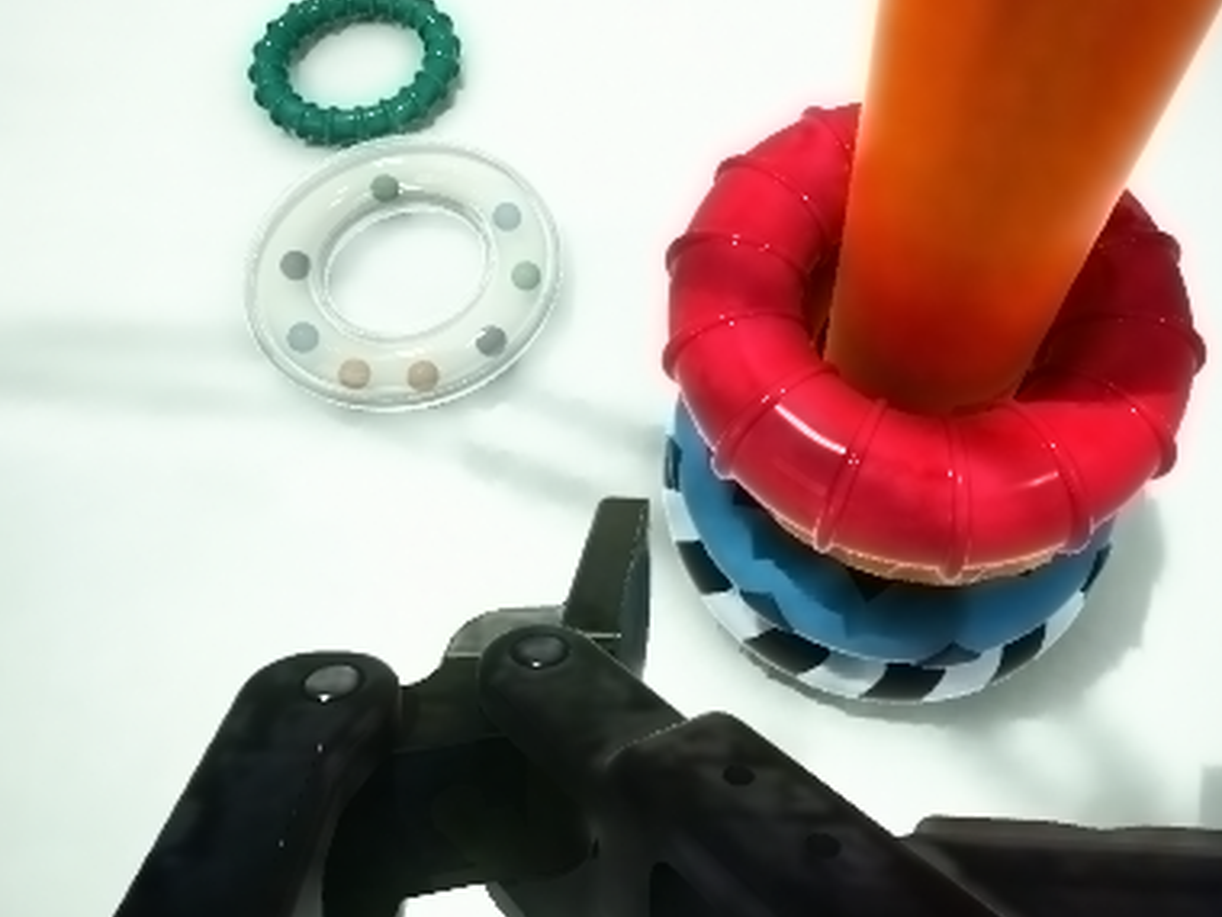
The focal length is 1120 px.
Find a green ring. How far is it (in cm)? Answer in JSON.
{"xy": [268, 62], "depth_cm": 33.8}
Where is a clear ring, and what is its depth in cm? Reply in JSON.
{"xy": [451, 181], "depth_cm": 30.4}
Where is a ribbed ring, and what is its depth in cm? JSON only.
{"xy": [1123, 361], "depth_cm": 18.3}
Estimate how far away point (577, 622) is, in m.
0.118
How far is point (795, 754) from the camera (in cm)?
24.7
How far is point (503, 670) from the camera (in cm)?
10.5
